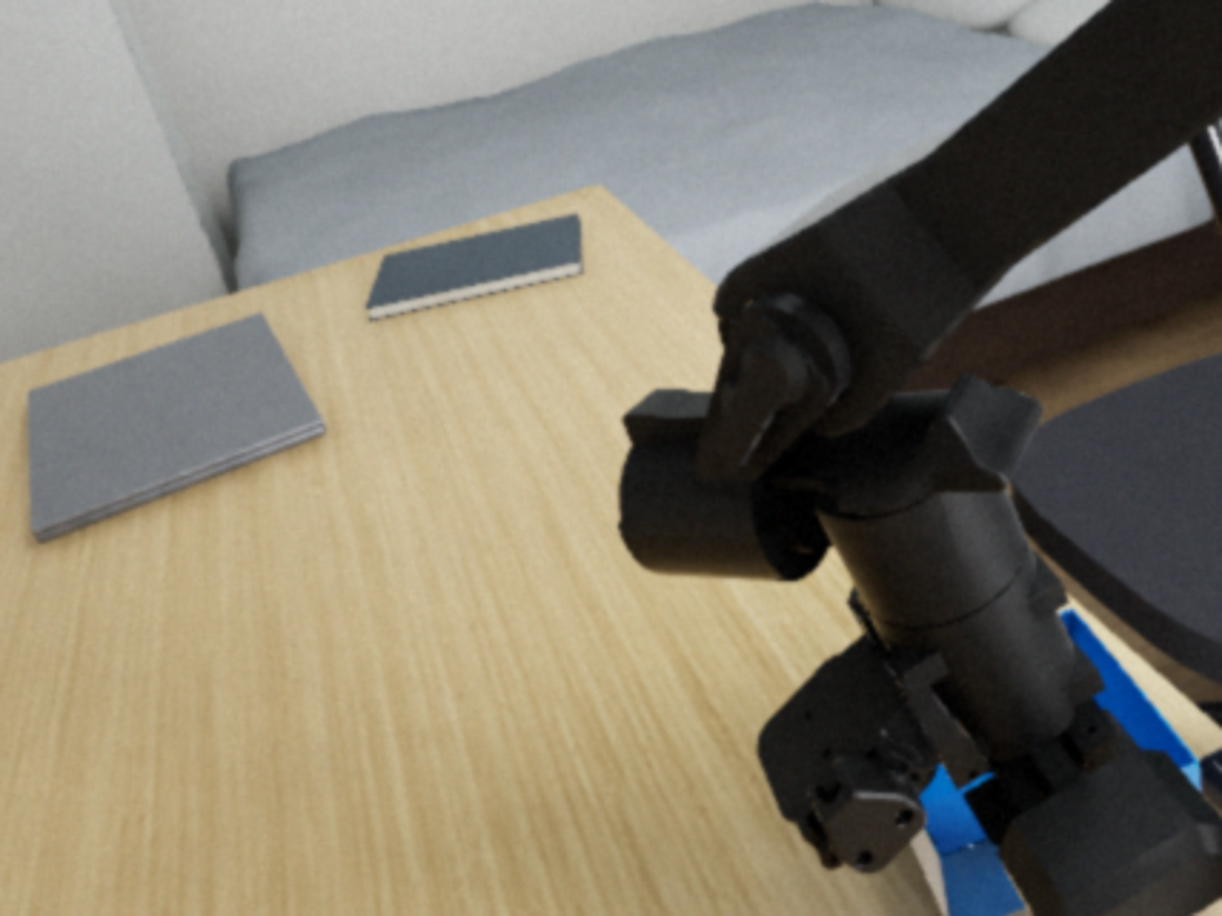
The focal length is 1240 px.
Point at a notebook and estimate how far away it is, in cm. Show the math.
Pixel: (533, 261)
Endpoints: (372, 289), (580, 243)
Span in pixels = √((580 − 372)² + (289 − 243)²) = 213 px
Physical span ≈ 21.0 cm
Distance from the camera = focal length × physical span ÷ span in pixels = 1240 × 21.0 ÷ 213 = 122.3 cm
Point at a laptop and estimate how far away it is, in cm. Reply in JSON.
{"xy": [238, 399], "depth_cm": 104.7}
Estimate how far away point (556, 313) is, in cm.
113.7
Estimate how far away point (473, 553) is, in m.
0.80
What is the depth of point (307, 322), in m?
1.22
